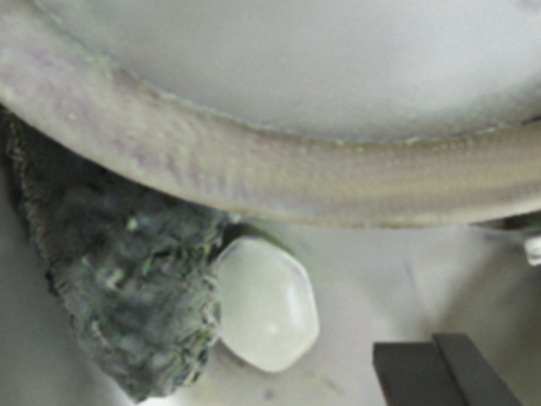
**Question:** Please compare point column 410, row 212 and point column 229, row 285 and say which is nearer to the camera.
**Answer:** point column 410, row 212

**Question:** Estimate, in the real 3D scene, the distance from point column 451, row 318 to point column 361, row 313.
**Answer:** 1.9 cm

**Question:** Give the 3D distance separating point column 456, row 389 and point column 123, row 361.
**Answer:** 9.4 cm

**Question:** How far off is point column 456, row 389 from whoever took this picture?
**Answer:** 12.6 cm

